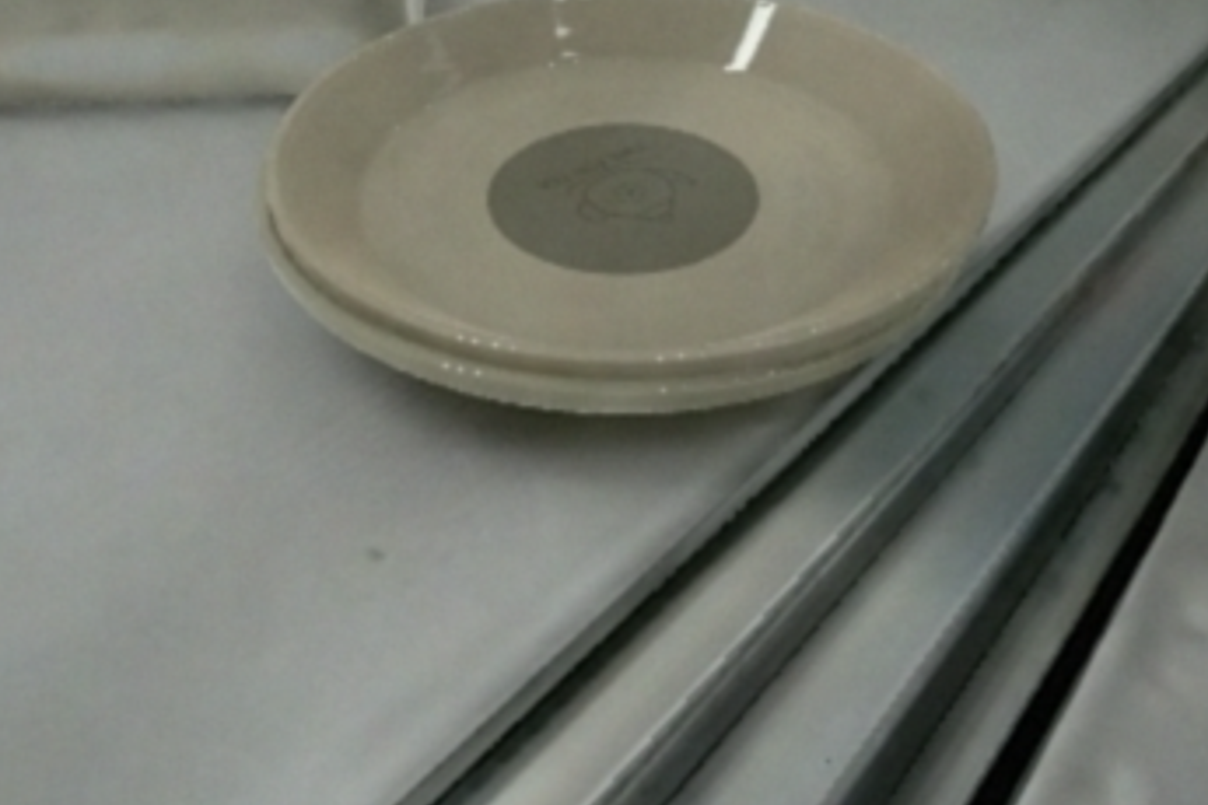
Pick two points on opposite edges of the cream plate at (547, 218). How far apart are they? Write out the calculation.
Physical size ~ 19.1 cm
Edges: (266, 183), (997, 183)
Size in the image = 997 - 266 = 731 px
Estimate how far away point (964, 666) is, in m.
0.170
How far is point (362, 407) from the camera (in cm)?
19.5
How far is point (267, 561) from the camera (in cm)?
16.3
